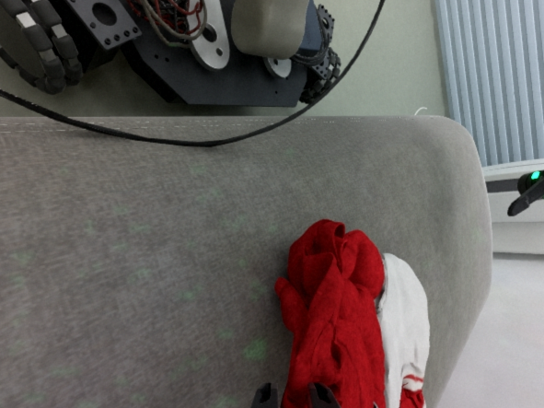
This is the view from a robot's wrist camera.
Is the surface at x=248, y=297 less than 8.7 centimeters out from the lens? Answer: no
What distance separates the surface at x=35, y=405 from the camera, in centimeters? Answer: 11.1 centimeters
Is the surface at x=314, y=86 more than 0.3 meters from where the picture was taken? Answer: yes
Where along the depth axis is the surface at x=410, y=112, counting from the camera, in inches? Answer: 56.1 inches
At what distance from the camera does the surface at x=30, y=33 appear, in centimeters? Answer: 31.8 centimeters
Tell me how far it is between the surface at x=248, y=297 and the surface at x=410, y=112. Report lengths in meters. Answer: 1.525 meters
